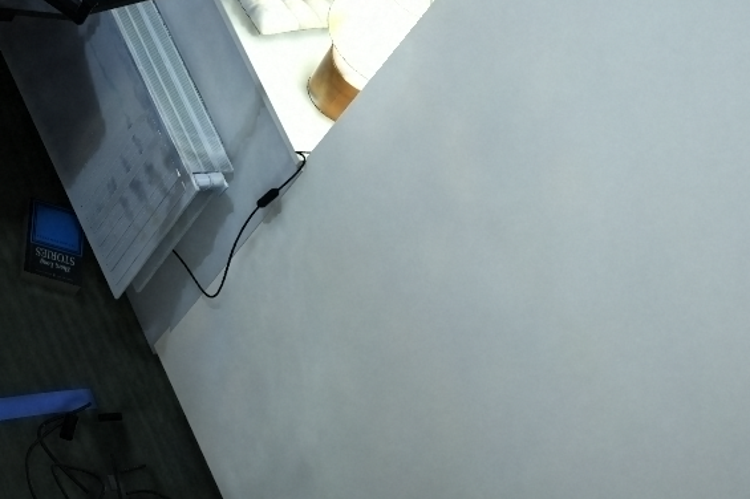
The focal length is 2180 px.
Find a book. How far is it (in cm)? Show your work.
Position in the image: (55, 226)
Edges: (21, 243), (83, 249)
Span in pixels = sqrt((83 - 21)^2 + (249 - 243)^2) = 62 px
Actual span ≈ 14.0 cm
Distance = focal length * actual span / span in pixels = 2180 * 14.0 / 62 = 492.3 cm
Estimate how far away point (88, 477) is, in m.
4.596
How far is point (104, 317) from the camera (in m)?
4.863
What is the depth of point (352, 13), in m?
4.314
